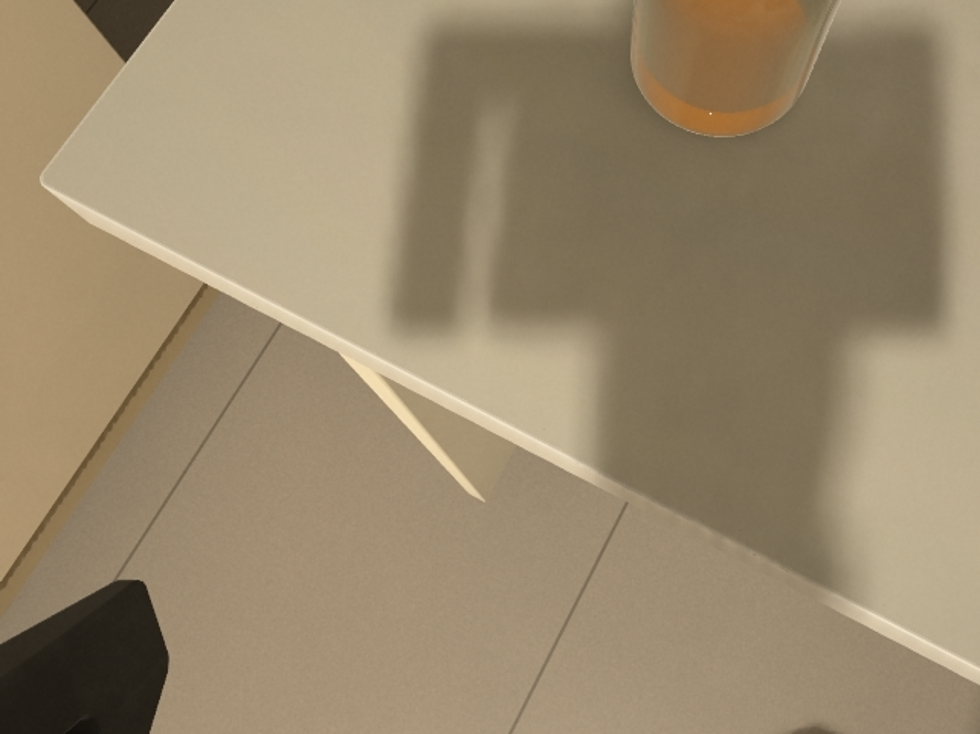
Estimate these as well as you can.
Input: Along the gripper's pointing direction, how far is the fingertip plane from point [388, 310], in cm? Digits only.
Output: 15.2
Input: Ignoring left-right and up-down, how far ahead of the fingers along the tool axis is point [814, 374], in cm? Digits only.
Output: 13.9
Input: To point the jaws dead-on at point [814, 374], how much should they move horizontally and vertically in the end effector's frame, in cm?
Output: right 6.5 / down 4.7
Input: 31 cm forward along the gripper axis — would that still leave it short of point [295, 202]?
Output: Nope.
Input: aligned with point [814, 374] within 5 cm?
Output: Nope.
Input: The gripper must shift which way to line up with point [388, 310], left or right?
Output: left
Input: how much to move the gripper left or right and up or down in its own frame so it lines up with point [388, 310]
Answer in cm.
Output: left 5.6 / down 3.3
